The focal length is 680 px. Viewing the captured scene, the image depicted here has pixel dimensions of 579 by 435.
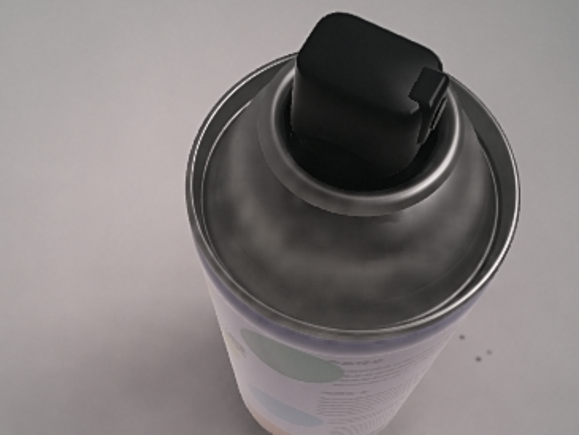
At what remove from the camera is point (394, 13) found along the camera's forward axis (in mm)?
314

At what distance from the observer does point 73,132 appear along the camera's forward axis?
0.29m

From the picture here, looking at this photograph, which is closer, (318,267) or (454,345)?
(318,267)

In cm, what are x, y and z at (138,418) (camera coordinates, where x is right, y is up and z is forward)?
(-5.3, -7.0, 23.1)

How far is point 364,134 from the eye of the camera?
0.314ft

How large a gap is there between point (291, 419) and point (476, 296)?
0.08 meters

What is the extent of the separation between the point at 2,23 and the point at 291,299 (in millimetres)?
258

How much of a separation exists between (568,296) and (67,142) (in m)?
0.21

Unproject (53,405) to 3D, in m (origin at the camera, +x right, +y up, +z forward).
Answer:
(-0.083, -0.066, 0.233)

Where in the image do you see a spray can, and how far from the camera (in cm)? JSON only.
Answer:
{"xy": [333, 211], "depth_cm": 10.1}

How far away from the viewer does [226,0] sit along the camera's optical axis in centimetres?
31.8

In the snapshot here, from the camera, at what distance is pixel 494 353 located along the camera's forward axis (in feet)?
0.79

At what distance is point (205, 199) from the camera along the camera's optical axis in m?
0.13

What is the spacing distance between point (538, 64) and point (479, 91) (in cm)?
3.0

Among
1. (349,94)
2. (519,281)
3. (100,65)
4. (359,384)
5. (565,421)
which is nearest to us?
(349,94)

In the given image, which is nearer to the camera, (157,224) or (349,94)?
(349,94)

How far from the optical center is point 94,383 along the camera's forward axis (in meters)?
0.24

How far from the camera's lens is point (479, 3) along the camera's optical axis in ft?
1.04
